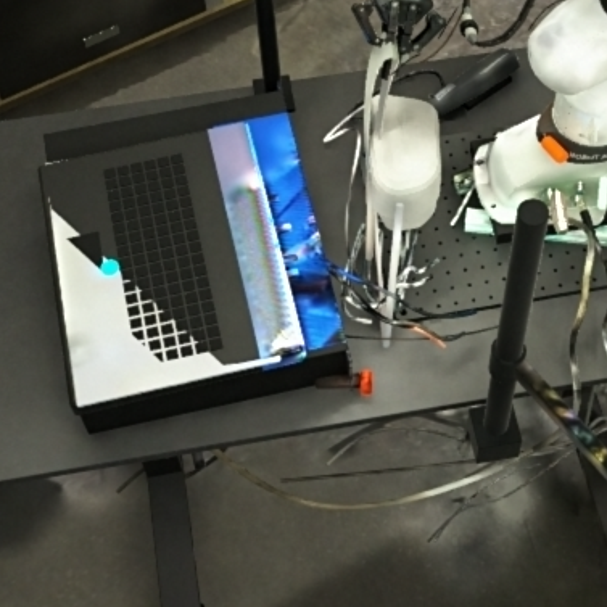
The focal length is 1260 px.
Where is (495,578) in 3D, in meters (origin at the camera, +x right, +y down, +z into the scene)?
(0.354, 0.505, 2.354)

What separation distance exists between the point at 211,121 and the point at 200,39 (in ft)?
4.08

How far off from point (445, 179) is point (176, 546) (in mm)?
883

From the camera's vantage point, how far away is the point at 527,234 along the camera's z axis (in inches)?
49.33

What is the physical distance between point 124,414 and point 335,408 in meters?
0.28

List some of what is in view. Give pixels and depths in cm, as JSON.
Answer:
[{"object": "laptop", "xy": [118, 229], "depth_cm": 172.5}, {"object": "dark grey power adapter", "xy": [467, 87], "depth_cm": 193.0}]

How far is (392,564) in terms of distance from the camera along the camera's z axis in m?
2.38

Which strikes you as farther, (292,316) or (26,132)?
(26,132)

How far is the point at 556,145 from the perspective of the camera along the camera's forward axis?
1.68 meters

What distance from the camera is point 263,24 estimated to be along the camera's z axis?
5.941 ft

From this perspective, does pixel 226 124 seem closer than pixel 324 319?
No

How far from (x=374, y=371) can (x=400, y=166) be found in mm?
286

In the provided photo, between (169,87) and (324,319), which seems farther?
(169,87)

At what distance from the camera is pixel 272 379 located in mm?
1685

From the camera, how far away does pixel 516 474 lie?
8.037 ft

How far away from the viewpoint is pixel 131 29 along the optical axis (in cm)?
278.3

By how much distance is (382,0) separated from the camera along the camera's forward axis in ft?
5.37

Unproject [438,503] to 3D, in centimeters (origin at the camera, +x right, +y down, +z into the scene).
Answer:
(25.9, 37.9, 243.0)
